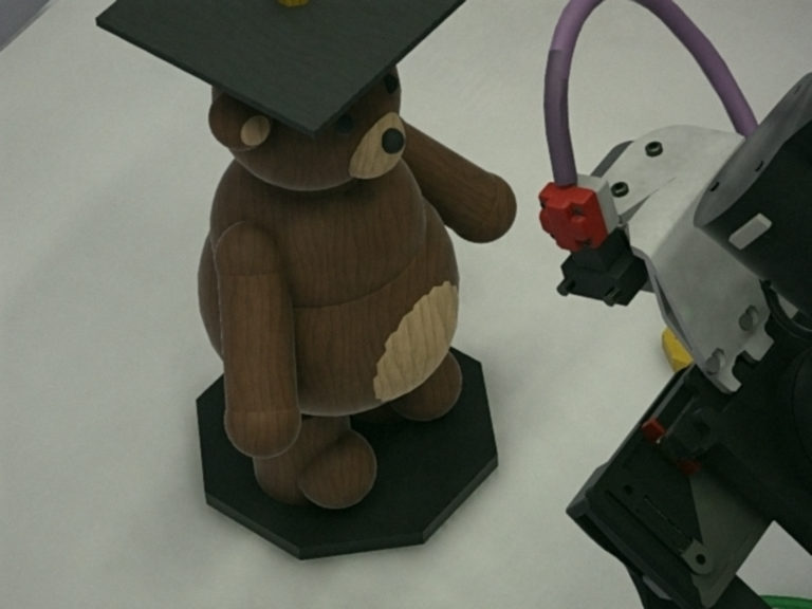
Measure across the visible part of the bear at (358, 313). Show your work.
Real size ≈ 10.3 cm
Opposite edges: (199, 303), (457, 320)
Size in the image = √((457 - 199)² + (320 - 303)²) = 259 px
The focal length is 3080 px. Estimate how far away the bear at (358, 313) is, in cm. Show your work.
Depth = focal length · real size / size in the image = 3080 · 10.3 / 259 = 122.5 cm
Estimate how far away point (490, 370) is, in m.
1.34
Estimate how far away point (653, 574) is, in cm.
90.8
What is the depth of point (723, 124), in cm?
143.2
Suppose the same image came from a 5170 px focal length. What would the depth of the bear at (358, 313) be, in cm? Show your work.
Depth = focal length · real size / size in the image = 5170 · 10.3 / 259 = 205.6 cm
